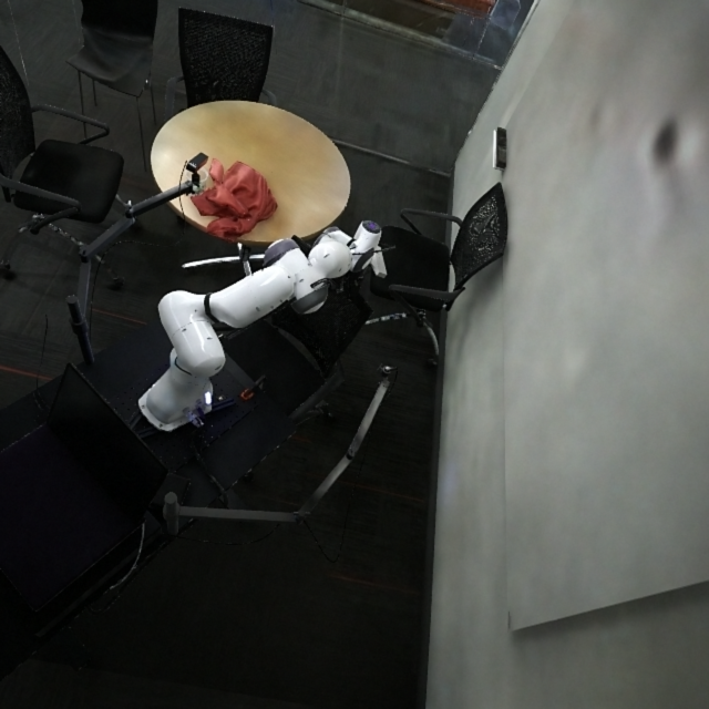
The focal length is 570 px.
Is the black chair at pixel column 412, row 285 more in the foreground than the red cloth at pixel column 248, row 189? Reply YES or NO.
NO
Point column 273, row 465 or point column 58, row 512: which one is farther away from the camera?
point column 273, row 465
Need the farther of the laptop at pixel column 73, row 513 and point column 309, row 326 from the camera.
point column 309, row 326
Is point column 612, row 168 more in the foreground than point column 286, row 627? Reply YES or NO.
YES
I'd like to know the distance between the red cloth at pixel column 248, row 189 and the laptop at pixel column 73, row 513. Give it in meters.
1.56
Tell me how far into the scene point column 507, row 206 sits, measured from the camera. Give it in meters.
2.66
